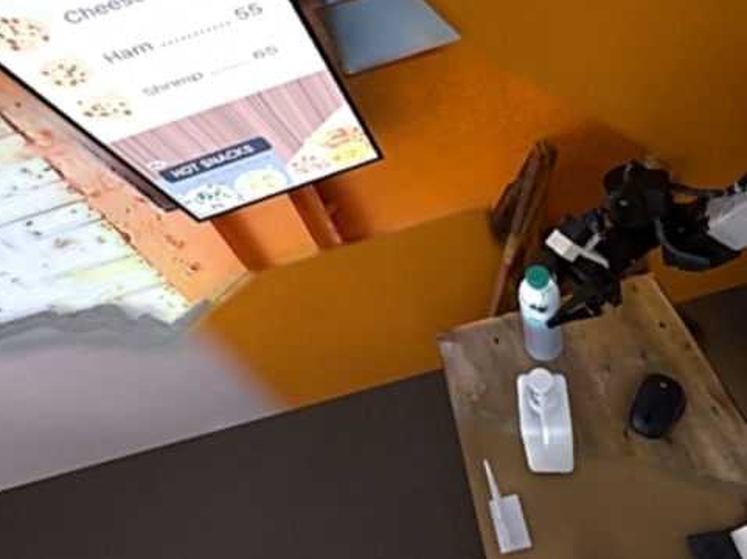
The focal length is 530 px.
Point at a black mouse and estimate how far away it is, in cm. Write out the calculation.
Location: (657, 401)
Edge pixels: (640, 434), (669, 377)
Size in the image = sqrt((669 - 640)^2 + (434 - 377)^2) = 64 px
Actual size: about 9.0 cm
Depth = focal length * actual size / size in the image = 530 * 9.0 / 64 = 74.5 cm
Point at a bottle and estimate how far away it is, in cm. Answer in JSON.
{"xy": [550, 347], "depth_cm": 72.8}
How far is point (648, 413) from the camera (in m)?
0.728
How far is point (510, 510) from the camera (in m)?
0.717
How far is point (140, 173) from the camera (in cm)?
112.3
